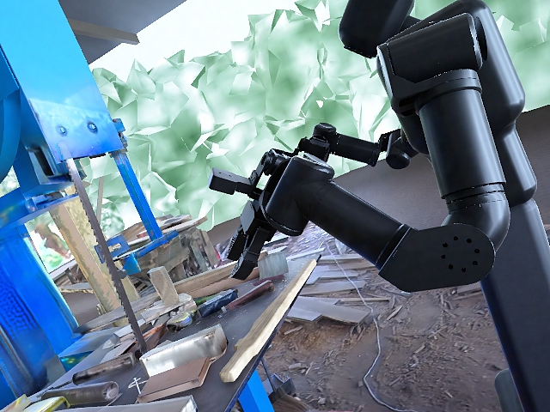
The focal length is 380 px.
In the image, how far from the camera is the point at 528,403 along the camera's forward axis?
824 millimetres

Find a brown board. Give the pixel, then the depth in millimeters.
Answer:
[154, 389], 705 millimeters

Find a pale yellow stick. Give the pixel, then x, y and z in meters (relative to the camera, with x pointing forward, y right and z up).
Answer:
[246, 345], at (0.711, -0.054, -0.261)

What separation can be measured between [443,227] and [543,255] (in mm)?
401

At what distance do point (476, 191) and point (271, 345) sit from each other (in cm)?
213.6

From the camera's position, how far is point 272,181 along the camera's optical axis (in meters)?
0.680

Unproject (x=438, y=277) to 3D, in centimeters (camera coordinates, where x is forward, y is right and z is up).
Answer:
(47.7, 20.6, -9.0)

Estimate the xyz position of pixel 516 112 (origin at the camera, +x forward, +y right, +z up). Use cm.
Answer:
(63.1, 40.0, 15.6)

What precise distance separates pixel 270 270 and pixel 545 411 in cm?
71.7

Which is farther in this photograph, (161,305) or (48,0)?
(161,305)

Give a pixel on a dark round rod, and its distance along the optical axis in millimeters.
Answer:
(100, 389), 753 millimeters

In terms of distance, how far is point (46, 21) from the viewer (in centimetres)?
85.5

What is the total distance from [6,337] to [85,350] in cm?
22.2

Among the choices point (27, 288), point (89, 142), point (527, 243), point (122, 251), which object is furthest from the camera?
point (27, 288)

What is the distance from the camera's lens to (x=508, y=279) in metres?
0.765

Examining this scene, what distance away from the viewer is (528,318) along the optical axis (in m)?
0.773

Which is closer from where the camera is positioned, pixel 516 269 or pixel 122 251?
pixel 516 269

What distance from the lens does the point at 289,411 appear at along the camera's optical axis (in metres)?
1.682

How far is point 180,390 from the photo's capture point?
686mm

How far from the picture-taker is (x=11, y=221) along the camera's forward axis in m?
1.149
